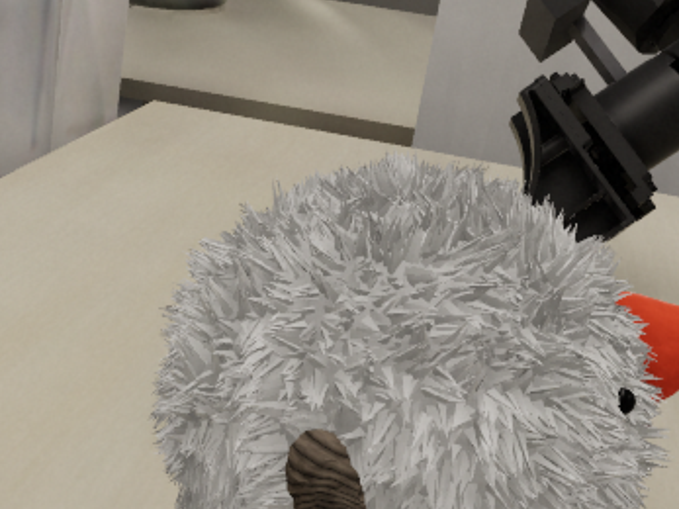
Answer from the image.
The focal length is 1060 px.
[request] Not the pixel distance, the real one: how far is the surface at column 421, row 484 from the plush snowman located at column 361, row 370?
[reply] 2 centimeters
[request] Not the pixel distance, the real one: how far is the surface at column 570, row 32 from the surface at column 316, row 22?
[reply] 127 centimeters
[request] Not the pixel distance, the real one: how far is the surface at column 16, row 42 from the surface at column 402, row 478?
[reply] 76 centimeters
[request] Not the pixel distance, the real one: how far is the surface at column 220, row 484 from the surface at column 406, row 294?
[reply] 5 centimeters
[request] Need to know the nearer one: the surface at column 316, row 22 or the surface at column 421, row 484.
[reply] The surface at column 421, row 484
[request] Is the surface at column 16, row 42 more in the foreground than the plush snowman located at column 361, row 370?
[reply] Nope
